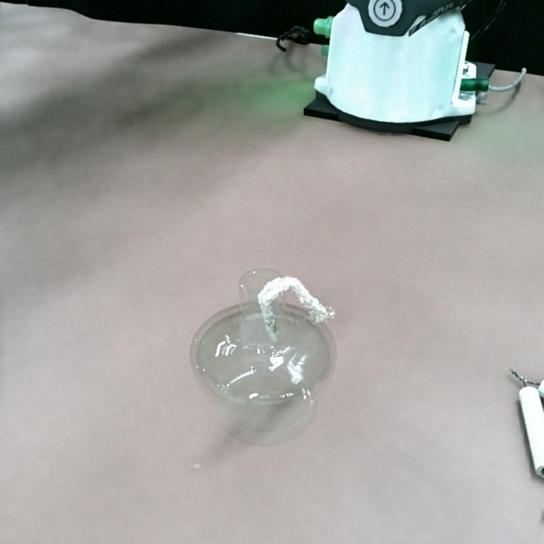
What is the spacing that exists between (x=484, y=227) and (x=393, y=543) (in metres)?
0.304

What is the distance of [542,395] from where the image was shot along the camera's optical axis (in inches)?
14.13

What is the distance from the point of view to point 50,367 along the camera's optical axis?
0.387 metres

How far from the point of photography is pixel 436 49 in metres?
0.635

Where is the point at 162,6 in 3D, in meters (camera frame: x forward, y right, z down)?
(1.017, -0.178, -0.433)

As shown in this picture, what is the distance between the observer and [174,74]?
2.730ft

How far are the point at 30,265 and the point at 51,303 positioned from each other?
55 millimetres

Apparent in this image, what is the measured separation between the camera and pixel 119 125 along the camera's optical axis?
2.276 feet

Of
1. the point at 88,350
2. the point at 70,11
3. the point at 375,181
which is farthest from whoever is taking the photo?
the point at 70,11

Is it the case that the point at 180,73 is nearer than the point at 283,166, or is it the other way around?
the point at 283,166

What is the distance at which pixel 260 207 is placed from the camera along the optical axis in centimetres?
54.6

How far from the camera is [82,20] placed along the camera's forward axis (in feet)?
3.466

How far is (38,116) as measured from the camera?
71.6 cm

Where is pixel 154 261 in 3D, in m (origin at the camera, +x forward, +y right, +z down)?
(0.480, -0.091, -0.008)

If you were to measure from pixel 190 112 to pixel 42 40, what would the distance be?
390 mm

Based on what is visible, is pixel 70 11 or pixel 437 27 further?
pixel 70 11

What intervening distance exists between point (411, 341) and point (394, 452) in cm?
9.1
